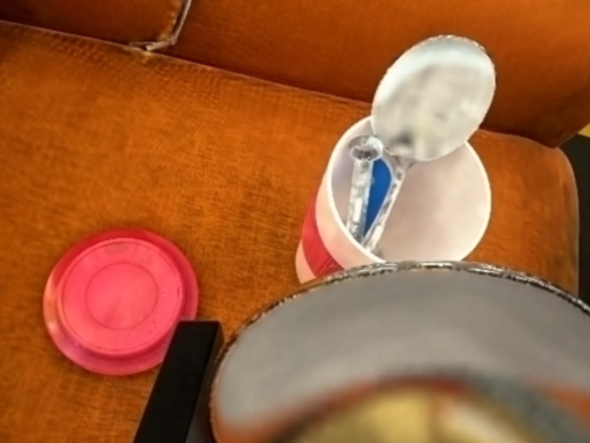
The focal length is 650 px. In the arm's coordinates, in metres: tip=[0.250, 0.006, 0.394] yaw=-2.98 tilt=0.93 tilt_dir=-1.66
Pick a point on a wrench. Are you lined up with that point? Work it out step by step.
Wrench: at (366, 174)
Spot straight below the gripper: (208, 418)
Offset right in the image ≈ 0.063 m
Offset up in the image ≈ 0.127 m
Image right, in the arm's axes = (cos(yaw), sin(yaw)) = (cos(-2.98), sin(-2.98)) = (-0.987, -0.161)
Image up, in the arm's axes = (-sin(yaw), cos(yaw)) = (0.161, -0.987)
Move = offset right × image right + offset up × image up = 0.063 × (-0.987, -0.161) + 0.127 × (0.161, -0.987) = (-0.042, -0.135) m
Target = tip + move = (0.250, 0.006) + (-0.042, -0.135) = (0.208, -0.129) m
Length of the move = √((-0.042)² + (-0.135)²) = 0.141 m
Lined up (within 0.02 m)? 0.141 ≥ 0.02, so no
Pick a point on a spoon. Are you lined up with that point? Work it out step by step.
Spoon: at (444, 85)
Spot straight below the gripper: (208, 418)
Offset right in the image ≈ 0.089 m
Offset up in the image ≈ 0.159 m
Image right, in the arm's axes = (cos(yaw), sin(yaw)) = (cos(-2.98), sin(-2.98)) = (-0.987, -0.161)
Image up, in the arm's axes = (-sin(yaw), cos(yaw)) = (0.161, -0.987)
Move = offset right × image right + offset up × image up = 0.089 × (-0.987, -0.161) + 0.159 × (0.161, -0.987) = (-0.062, -0.171) m
Target = tip + move = (0.250, 0.006) + (-0.062, -0.171) = (0.188, -0.165) m
Length of the move = √((-0.062)² + (-0.171)²) = 0.182 m
Lined up (within 0.02 m)? 0.182 ≥ 0.02, so no
